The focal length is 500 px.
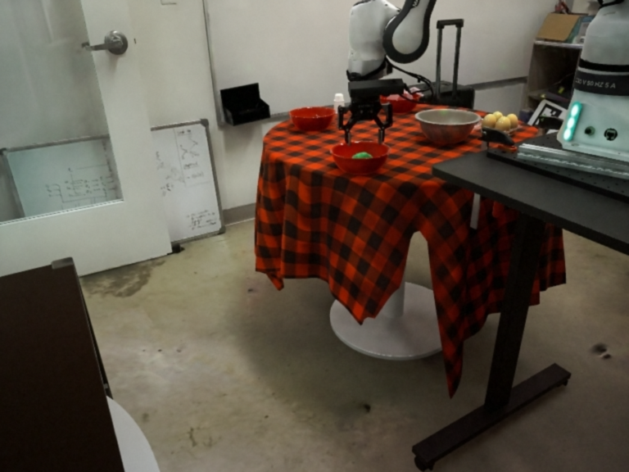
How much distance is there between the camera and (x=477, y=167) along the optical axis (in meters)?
1.042

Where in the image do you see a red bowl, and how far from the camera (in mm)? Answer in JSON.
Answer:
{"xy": [361, 167], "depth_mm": 1274}

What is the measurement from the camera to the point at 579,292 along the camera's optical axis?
6.923 ft

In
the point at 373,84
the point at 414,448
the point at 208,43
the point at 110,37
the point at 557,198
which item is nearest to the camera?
the point at 557,198

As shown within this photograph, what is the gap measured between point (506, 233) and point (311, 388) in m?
0.795

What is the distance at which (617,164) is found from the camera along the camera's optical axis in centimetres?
92.9

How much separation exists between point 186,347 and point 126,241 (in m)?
0.758

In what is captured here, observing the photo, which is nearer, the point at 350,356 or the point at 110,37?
the point at 350,356

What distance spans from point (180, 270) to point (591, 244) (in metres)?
2.018

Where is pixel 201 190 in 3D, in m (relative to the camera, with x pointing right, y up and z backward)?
(-0.582, 0.233, -2.563)

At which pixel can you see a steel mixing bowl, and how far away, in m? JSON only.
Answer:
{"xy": [447, 132], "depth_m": 1.478}

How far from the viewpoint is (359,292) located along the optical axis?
1346mm

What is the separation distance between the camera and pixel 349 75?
47.67 inches

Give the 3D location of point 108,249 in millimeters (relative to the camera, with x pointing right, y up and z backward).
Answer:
(-965, -63, -2338)

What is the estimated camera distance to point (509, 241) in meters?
1.389

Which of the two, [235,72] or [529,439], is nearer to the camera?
[529,439]

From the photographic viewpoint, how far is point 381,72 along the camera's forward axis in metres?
1.201

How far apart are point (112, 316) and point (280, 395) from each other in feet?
2.778

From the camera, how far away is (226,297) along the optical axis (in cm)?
214.4
